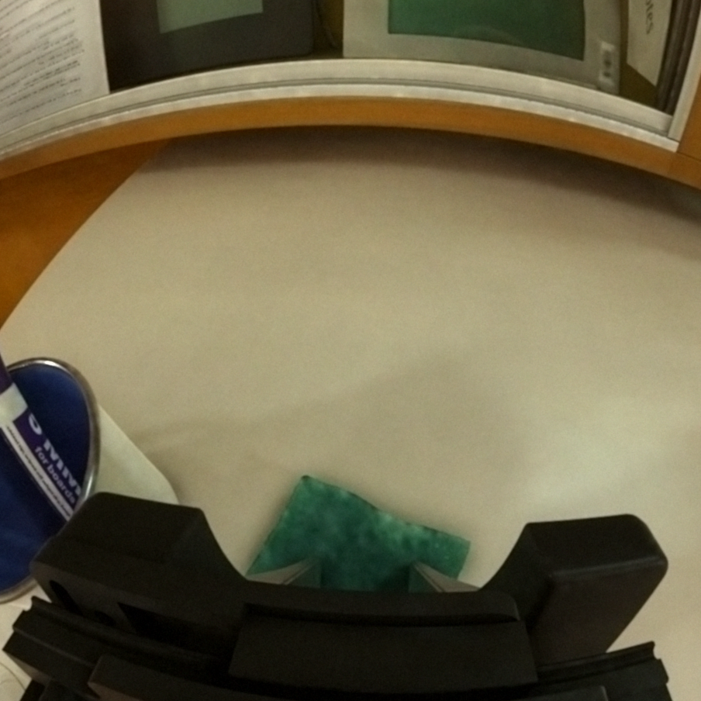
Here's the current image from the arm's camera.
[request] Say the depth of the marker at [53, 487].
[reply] 0.132 m from the camera.
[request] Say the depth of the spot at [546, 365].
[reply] 0.226 m from the camera.
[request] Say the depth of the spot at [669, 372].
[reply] 0.219 m from the camera.
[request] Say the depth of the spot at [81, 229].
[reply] 0.358 m from the camera.
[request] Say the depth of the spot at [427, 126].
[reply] 0.282 m from the camera.
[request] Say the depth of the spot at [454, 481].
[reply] 0.186 m from the camera.
